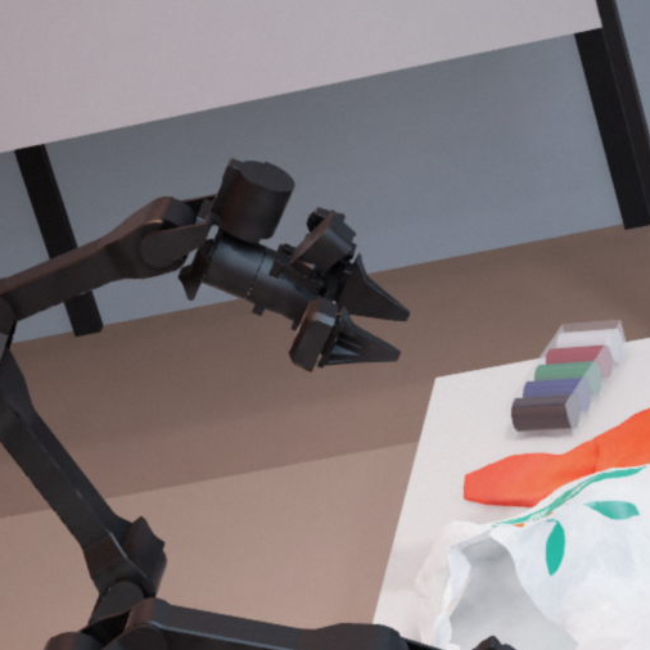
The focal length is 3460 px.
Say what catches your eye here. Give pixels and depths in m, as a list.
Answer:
- white plastic bag (594, 553): 3.294 m

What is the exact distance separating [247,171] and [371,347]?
206mm

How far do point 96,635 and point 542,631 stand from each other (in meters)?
0.669

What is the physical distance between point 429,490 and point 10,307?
0.601 meters

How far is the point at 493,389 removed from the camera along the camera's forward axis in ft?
12.967

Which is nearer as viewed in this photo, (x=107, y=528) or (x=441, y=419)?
(x=107, y=528)

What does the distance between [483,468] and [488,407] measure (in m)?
0.162

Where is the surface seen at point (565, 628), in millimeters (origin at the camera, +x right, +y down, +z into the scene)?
(229, 289, 3290)

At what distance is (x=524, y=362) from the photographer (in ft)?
13.112

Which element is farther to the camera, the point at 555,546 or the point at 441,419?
the point at 441,419

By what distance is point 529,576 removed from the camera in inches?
128.23

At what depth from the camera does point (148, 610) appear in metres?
2.815

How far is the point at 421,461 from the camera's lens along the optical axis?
150.88 inches

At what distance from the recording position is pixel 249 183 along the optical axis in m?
3.288

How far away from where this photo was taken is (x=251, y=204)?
3.294 metres

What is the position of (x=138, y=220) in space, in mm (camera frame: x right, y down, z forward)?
(-181, -101, 3341)

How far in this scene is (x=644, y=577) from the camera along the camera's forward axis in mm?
3290

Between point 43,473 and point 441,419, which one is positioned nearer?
point 43,473
